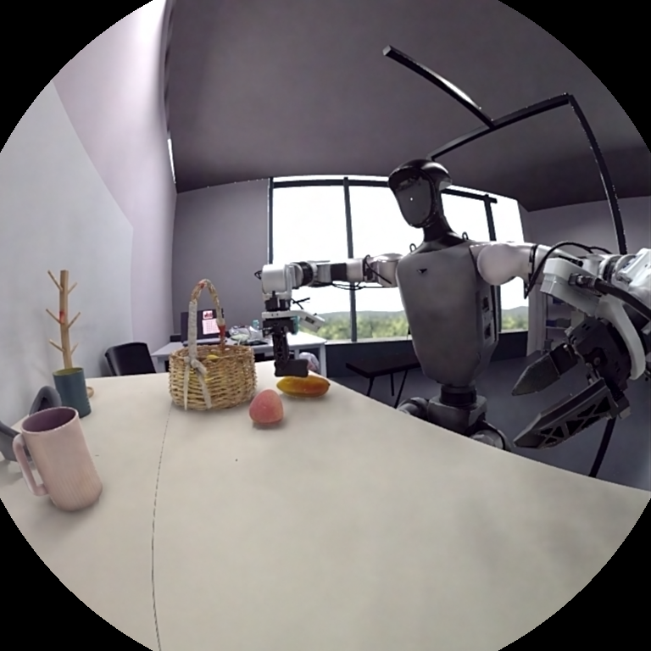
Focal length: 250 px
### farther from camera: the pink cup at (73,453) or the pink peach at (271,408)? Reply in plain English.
The pink peach.

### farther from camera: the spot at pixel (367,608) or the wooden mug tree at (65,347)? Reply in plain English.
The wooden mug tree at (65,347).

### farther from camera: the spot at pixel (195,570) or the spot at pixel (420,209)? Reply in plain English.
The spot at pixel (420,209).

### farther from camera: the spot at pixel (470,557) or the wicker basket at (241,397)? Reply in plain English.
The wicker basket at (241,397).

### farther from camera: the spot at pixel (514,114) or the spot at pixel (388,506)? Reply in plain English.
The spot at pixel (514,114).

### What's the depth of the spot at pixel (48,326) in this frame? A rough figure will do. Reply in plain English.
Estimated at 40 centimetres.

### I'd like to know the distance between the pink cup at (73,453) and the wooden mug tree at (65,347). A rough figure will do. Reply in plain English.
I get 48 centimetres.

